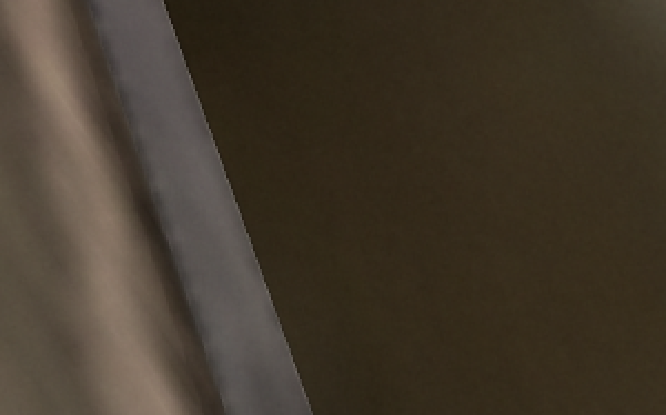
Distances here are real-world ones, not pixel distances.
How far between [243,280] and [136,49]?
19 mm

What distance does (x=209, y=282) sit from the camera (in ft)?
0.32

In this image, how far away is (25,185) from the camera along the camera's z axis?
9.3 cm

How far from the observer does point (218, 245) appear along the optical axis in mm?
100

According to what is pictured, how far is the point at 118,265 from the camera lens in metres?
0.09

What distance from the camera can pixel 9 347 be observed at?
0.281ft

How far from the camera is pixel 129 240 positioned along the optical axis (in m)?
0.09

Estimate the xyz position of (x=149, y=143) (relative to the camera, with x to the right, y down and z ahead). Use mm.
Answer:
(-12, -4, 103)

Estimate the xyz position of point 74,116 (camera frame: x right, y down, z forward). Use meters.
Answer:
(-0.016, -0.006, 0.098)

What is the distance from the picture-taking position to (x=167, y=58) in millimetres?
108

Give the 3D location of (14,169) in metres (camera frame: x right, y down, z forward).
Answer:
(-0.019, -0.002, 0.093)

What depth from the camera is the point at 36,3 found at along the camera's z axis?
0.335 feet

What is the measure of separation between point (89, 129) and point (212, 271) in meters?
0.01

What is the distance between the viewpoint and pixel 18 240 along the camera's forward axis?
9.0 cm

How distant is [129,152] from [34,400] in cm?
2.0
